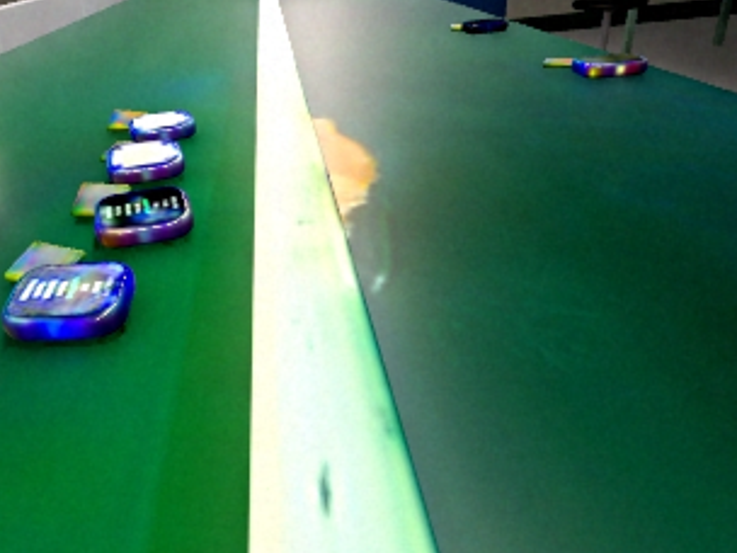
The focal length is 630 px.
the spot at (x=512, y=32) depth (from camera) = 32.3 inches
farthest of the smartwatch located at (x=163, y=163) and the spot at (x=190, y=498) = The smartwatch located at (x=163, y=163)
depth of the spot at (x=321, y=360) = 8.5 inches
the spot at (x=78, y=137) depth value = 19.1 inches
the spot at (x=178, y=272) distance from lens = 10.9 inches
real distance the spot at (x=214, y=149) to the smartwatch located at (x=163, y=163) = 2.7 inches
